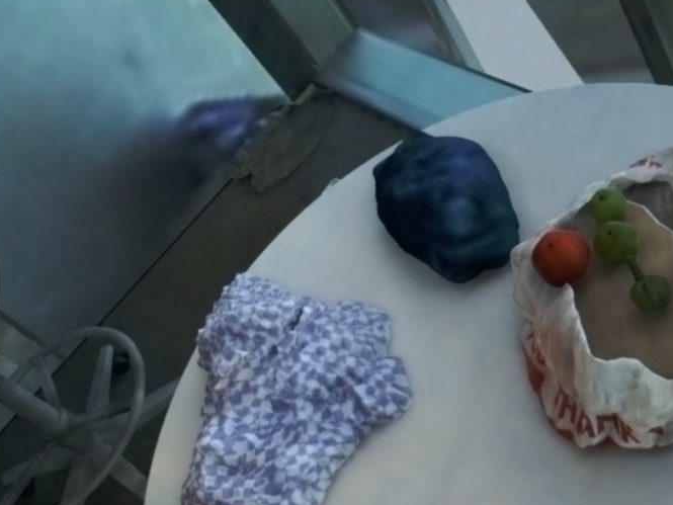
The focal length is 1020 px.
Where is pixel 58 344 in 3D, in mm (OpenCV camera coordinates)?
(-676, 224, 2509)

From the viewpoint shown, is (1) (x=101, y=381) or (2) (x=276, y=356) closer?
(2) (x=276, y=356)

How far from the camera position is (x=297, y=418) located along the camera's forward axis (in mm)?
1278

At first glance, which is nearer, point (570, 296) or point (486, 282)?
point (570, 296)

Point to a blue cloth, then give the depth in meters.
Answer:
[455, 237], 1.299 meters

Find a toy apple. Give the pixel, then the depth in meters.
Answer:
(606, 239), 1.103 meters

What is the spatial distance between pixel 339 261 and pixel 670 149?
1.601 feet

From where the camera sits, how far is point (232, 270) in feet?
9.066

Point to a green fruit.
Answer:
(608,203)

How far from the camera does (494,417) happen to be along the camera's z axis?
1.186 meters

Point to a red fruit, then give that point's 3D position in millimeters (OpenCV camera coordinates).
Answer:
[568,258], at (254, 7, 1106)

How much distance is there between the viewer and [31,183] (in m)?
2.653

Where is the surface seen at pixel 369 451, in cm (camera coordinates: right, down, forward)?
(4.1, 24.4, 125.2)

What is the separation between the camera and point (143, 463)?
2525 millimetres

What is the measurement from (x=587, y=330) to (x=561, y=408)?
9.1cm

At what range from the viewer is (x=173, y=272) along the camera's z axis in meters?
2.891

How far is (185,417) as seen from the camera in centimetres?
145.0

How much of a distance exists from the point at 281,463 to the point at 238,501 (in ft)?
0.229

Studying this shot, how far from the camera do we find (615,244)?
1096 mm

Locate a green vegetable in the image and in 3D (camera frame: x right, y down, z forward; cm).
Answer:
(646, 288), at (32.1, 3.8, 104.4)

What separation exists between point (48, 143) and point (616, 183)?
5.859 feet

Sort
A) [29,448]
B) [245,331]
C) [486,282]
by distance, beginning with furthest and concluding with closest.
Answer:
[29,448]
[245,331]
[486,282]

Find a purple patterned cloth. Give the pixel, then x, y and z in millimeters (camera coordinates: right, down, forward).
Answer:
[260,401], at (-99, 194, 1340)
